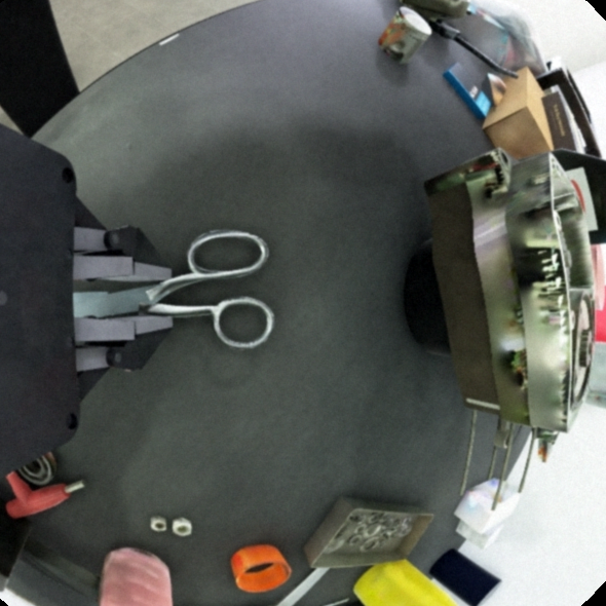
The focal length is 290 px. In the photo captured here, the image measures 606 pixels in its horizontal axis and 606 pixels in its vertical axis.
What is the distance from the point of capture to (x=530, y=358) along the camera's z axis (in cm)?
13.6

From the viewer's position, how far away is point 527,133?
0.275 meters

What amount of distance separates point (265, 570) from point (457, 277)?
31.5 cm

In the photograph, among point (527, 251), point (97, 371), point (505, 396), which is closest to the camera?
point (97, 371)

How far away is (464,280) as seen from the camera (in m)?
0.177

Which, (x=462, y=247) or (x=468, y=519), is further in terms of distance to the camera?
(x=468, y=519)

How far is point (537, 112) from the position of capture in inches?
10.36

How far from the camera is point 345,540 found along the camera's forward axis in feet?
0.727

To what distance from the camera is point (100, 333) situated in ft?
0.291

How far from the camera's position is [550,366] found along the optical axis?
123 millimetres

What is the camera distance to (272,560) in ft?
0.576

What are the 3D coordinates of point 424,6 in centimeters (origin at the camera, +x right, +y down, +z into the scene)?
(18.1, -42.6, 23.0)

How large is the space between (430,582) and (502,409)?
0.829 feet

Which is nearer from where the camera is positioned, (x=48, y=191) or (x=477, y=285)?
(x=48, y=191)

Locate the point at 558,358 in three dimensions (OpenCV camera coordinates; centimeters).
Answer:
(14.6, 3.2, 11.8)

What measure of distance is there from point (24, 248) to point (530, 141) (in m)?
0.515

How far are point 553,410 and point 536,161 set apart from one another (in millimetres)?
156

